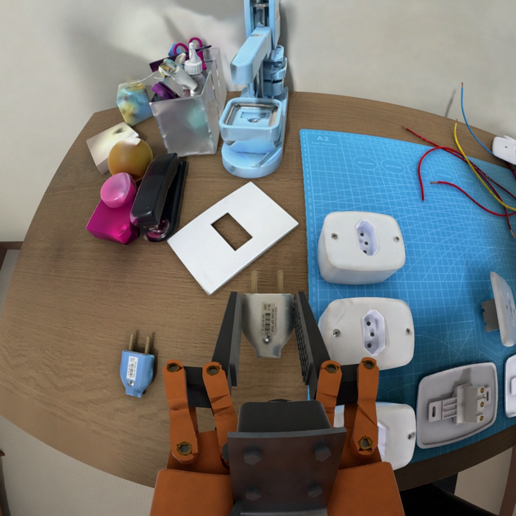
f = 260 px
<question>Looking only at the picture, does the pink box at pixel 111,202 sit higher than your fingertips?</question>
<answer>Yes.</answer>
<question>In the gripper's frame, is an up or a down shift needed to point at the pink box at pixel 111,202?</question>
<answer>Up.</answer>
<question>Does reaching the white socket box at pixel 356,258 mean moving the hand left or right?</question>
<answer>Right.</answer>
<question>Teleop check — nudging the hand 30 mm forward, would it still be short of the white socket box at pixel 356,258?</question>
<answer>Yes.</answer>
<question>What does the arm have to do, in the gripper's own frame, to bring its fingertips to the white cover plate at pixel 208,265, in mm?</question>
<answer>58 mm left, 17 mm down and 89 mm forward.</answer>
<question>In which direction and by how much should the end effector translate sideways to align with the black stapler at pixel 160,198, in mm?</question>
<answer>112 mm left.</answer>
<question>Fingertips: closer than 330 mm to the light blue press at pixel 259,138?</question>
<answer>Yes.</answer>
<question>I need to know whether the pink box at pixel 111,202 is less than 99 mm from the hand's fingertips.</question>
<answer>No.</answer>
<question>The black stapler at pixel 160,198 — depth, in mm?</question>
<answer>Around 263 mm.</answer>
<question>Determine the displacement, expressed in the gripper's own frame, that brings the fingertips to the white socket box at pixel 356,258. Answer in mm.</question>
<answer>79 mm right, 12 mm up and 48 mm forward.</answer>
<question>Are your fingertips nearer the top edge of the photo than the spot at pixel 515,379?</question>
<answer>Yes.</answer>
